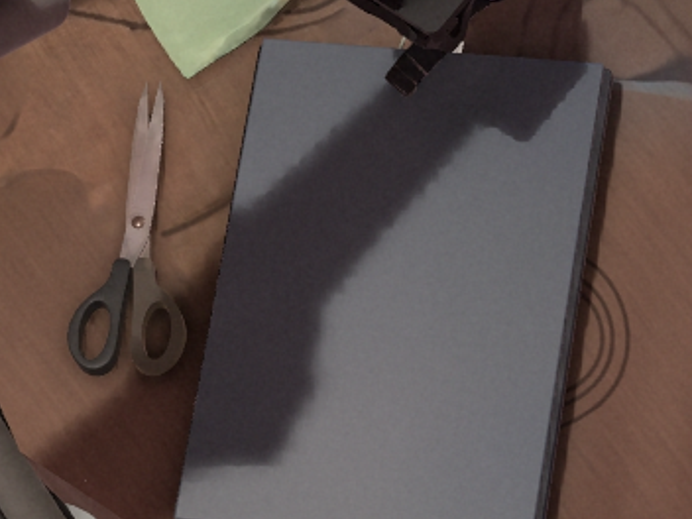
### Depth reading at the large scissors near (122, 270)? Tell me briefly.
2.32 m or so.

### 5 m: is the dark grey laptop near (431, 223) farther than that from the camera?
No

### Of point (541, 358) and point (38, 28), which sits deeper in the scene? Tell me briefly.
That would be point (541, 358).

